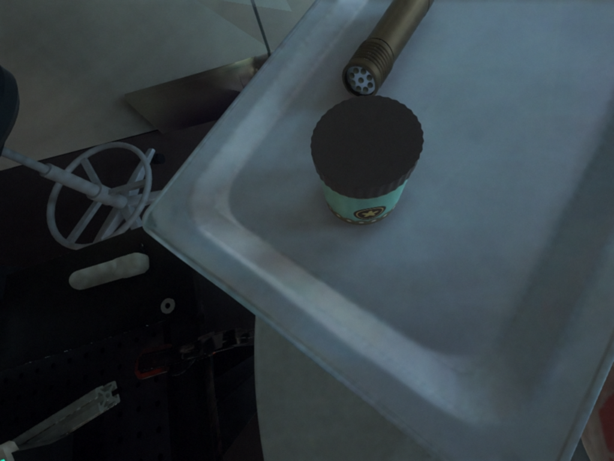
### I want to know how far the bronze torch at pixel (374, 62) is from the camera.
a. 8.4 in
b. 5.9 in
b

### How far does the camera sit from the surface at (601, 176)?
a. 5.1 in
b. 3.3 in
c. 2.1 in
a

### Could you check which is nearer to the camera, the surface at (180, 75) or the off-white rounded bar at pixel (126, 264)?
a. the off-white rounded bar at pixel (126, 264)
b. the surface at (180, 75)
a

